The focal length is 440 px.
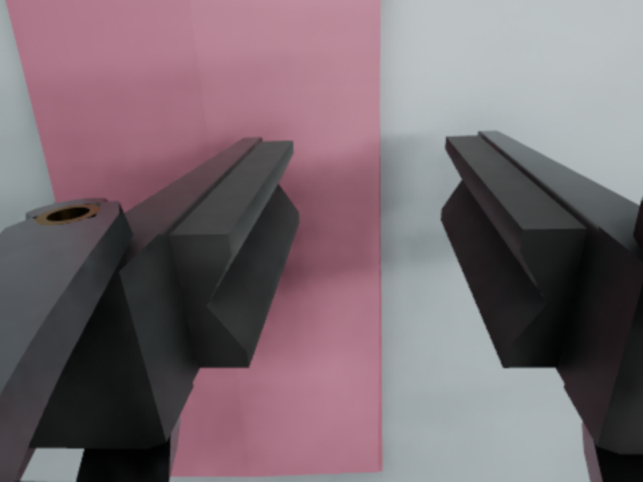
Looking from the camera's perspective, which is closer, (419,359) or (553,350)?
(553,350)

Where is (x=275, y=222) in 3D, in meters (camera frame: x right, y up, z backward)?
(-0.010, 0.004, -0.096)

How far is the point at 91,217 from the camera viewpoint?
0.047 meters

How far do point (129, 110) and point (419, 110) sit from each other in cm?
8.7

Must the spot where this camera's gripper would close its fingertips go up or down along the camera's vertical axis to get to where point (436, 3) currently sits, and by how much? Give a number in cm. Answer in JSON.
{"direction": "up", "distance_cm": 5.3}

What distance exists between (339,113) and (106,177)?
7.6cm

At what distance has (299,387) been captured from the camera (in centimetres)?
16.4

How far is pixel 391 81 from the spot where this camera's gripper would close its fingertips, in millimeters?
42

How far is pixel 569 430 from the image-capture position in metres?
0.172

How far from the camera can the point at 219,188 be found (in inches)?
2.91

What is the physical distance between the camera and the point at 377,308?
15.3 cm

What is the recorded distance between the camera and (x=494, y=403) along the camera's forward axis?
16.9 centimetres

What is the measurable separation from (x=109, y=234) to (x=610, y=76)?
0.145 meters

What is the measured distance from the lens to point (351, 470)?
6.97 inches

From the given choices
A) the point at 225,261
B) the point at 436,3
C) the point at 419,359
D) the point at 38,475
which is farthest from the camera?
the point at 38,475

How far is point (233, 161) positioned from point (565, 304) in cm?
6.2

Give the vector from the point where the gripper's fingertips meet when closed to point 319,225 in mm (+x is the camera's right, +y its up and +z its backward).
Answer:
(-12, -10, -35)

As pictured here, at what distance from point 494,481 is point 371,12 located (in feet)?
0.602

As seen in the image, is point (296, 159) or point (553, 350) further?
point (296, 159)

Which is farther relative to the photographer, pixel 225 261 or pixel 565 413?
pixel 565 413

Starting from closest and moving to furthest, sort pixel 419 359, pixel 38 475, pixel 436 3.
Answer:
1. pixel 436 3
2. pixel 419 359
3. pixel 38 475

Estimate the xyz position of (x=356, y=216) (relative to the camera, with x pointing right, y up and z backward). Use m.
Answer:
(0.012, 0.008, -0.142)

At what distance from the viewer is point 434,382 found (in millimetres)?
167

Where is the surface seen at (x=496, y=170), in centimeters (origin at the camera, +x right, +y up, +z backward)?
(3.0, 1.2, -7.5)

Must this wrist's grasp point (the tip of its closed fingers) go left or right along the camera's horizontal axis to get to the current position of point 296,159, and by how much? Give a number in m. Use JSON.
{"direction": "left", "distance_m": 0.019}

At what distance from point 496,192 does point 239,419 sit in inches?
5.56

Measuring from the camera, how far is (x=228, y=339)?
6.3 centimetres
